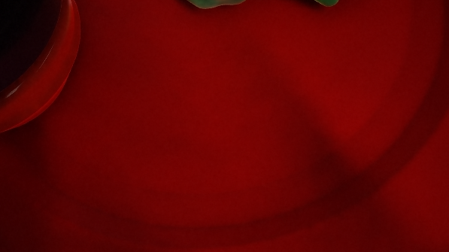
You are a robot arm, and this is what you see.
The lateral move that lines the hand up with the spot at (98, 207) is 3.7 cm to the left.
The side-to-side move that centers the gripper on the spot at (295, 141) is 2.2 cm to the right.
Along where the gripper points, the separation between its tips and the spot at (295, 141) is 5.6 cm.
